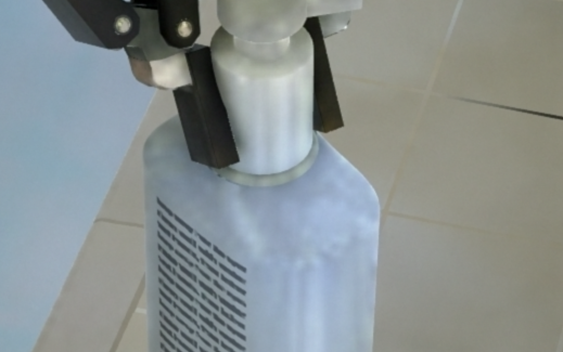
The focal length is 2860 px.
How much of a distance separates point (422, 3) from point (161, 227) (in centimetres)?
84.9

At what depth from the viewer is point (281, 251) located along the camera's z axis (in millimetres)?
843

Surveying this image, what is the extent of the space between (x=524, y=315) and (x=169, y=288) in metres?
0.636

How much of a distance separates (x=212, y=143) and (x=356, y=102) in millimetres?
808

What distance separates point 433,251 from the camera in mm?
1543

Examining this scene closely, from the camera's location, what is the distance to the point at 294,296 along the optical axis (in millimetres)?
852

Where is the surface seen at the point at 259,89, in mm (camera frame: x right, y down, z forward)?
(-6, -25, 823)

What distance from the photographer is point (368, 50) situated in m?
1.676

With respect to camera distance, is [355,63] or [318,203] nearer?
[318,203]

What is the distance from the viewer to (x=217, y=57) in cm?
82.7

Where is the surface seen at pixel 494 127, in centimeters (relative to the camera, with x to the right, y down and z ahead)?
(12.1, -2.8, 162.6)

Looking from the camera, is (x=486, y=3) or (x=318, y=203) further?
(x=486, y=3)

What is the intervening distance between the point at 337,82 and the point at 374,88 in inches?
0.85

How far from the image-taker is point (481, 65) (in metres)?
1.668

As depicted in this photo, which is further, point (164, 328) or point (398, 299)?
point (398, 299)

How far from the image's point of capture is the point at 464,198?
1.578 meters

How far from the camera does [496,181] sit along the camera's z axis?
62.59 inches
